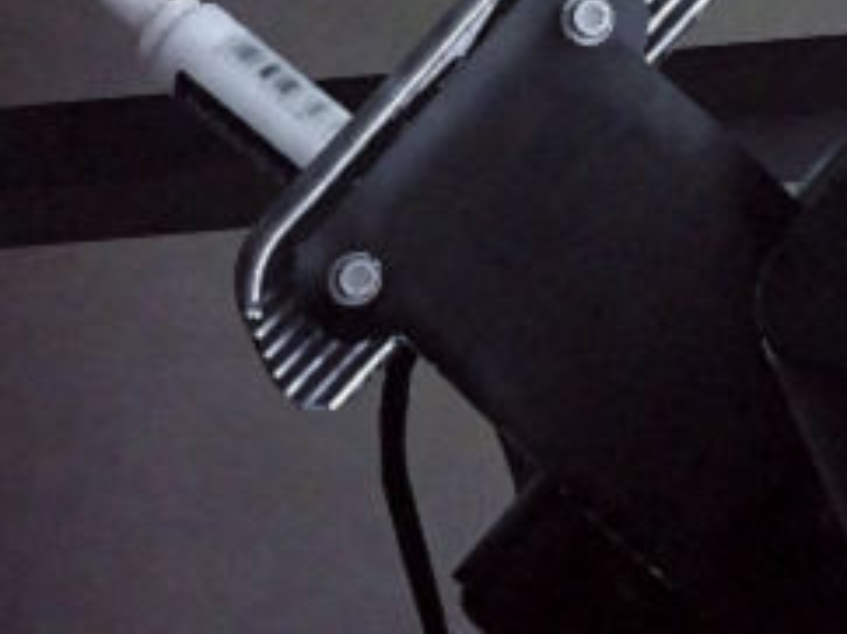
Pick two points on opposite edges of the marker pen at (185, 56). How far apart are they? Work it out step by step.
Physical span ≈ 1.5 cm
Edges: (161, 87), (223, 12)
Span in pixels = √((223 - 161)² + (87 - 12)²) = 97 px
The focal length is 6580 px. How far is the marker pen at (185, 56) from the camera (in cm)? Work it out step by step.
Distance = focal length × physical span / span in pixels = 6580 × 1.5 / 97 = 101.8 cm
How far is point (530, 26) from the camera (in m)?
0.86
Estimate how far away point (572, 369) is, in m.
0.86
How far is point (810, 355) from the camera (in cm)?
77.7
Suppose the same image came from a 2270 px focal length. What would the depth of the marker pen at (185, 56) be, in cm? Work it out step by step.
Distance = focal length × physical span / span in pixels = 2270 × 1.5 / 97 = 35.1 cm
